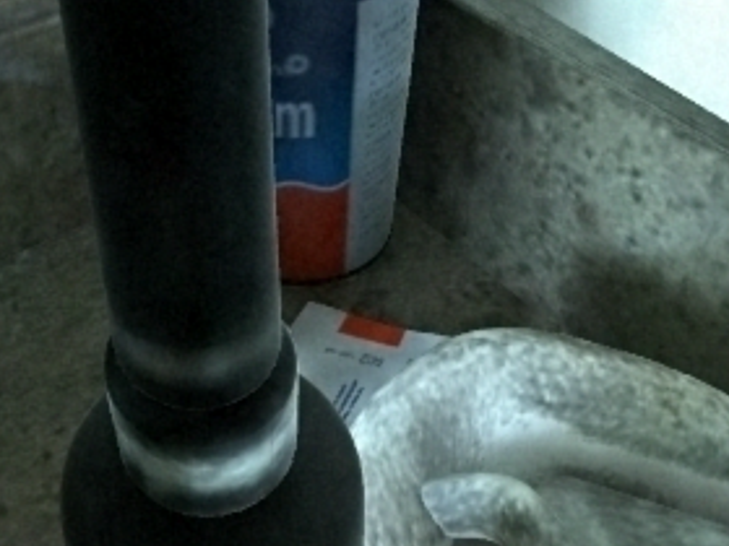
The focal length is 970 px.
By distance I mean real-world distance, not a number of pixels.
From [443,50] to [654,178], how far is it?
7.4cm

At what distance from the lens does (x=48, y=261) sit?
298mm

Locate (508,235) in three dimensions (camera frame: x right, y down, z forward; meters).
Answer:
(0.042, -0.011, 0.293)

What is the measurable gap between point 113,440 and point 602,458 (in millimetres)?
161

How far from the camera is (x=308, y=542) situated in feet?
0.222

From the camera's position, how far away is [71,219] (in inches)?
11.92

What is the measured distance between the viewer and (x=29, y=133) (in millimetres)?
273

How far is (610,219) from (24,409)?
164mm

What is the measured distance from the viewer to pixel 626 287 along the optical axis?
0.265 metres

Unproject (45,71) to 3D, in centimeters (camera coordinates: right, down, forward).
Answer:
(-8.9, -5.6, 26.4)

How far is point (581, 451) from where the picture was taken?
214 millimetres

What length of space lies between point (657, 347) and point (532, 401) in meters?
0.065

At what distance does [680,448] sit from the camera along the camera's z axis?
20.8cm

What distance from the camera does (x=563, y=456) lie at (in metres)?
0.214

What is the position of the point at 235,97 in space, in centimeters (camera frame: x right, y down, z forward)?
(-0.6, -0.8, 4.3)

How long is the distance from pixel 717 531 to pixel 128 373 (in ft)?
0.546

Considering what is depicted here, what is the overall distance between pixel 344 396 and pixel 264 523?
19.3 centimetres

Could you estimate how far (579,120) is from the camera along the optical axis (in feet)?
0.838
